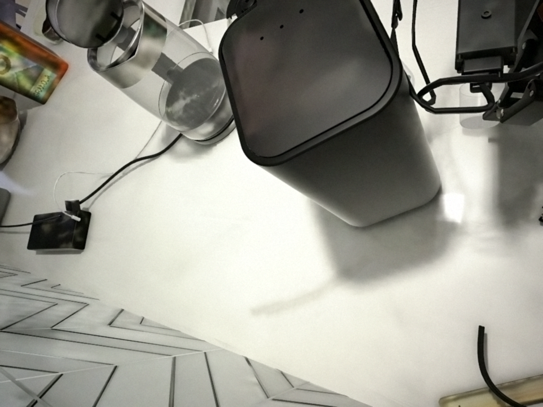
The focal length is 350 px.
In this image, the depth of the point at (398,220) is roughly 46.3 centimeters.
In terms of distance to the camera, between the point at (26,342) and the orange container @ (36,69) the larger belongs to the orange container @ (36,69).
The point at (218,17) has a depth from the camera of 99.7 centimeters.
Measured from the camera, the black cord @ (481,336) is 36.4 centimeters away.
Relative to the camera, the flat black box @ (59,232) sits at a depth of 80.4 centimeters.
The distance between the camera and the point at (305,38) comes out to 28.4 centimeters.
